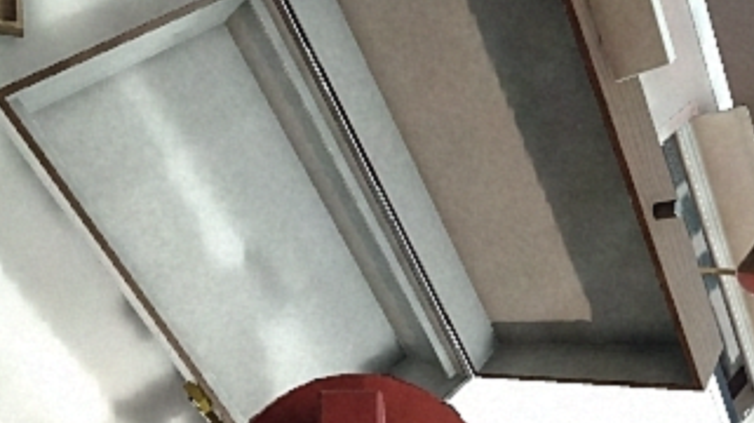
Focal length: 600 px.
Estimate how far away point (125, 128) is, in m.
0.359
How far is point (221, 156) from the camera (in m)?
0.389
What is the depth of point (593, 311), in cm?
36.1
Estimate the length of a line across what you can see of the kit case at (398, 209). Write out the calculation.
Physical size ≈ 28.1 cm
Edges: (167, 354), (671, 40)
Apparent size = √((671 - 167)² + (354 - 40)²) = 594 px
